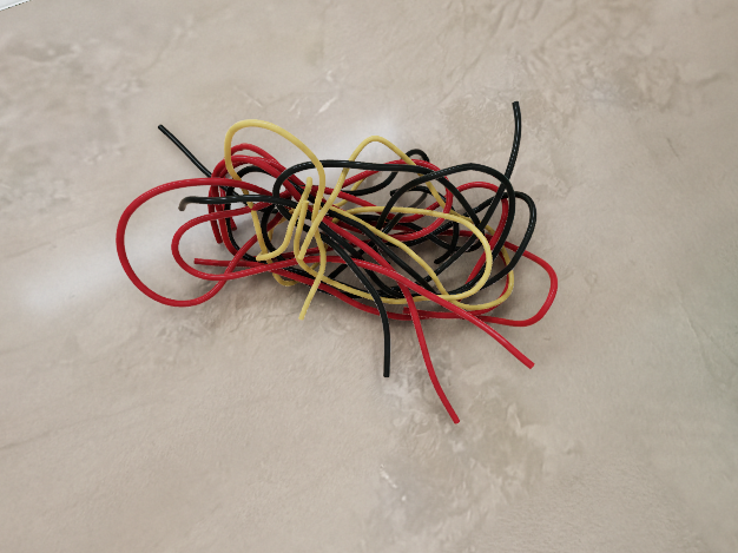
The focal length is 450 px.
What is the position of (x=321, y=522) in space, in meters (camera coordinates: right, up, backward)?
(-0.022, -0.115, -0.211)

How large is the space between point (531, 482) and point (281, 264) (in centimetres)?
16.3

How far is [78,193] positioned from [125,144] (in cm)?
3.7

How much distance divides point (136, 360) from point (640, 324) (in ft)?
0.873

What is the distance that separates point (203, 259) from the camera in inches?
9.27

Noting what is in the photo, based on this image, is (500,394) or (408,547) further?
(500,394)

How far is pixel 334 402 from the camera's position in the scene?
226 mm

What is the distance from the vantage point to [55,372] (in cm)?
22.0

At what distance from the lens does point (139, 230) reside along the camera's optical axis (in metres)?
0.241

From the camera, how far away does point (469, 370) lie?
235 millimetres

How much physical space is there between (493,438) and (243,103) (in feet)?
0.758

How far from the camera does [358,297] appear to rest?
235 millimetres

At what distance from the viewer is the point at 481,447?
8.90 inches

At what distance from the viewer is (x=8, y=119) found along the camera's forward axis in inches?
9.92

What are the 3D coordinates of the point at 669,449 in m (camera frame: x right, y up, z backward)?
(0.154, -0.089, -0.233)

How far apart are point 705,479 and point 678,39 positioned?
27.3 cm

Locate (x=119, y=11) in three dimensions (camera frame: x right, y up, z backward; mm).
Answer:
(-152, 161, -276)

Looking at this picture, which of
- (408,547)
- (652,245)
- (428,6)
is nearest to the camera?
(408,547)

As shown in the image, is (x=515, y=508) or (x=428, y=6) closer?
(x=515, y=508)

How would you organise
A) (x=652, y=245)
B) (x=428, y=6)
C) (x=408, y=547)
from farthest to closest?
(x=428, y=6), (x=652, y=245), (x=408, y=547)

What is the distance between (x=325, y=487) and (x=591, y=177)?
0.228 m

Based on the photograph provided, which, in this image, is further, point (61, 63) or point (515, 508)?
point (61, 63)

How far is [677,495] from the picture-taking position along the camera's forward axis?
0.227m
